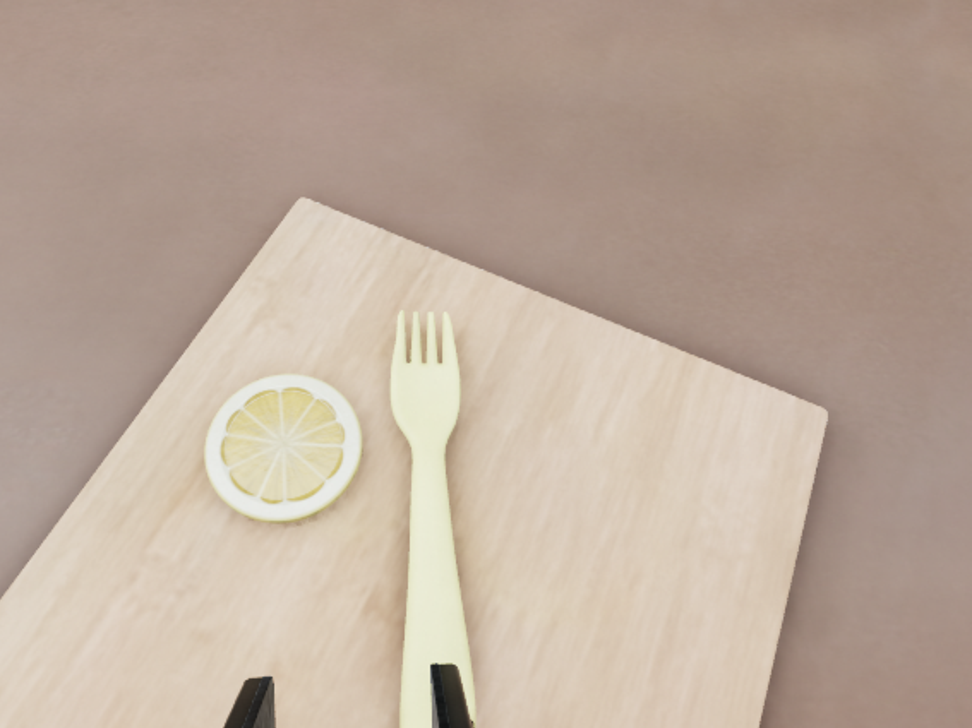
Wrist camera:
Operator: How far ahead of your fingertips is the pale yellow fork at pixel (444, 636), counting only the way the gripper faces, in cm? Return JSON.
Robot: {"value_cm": 6.0}
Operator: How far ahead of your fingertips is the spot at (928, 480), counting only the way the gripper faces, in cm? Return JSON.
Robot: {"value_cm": 10.4}
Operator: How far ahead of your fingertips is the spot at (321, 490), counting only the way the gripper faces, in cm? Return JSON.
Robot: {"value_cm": 8.7}
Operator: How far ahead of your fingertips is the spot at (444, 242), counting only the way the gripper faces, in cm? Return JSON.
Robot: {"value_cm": 16.2}
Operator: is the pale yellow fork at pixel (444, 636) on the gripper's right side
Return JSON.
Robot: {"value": true}
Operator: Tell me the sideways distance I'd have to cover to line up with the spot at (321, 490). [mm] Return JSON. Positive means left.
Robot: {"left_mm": 16}
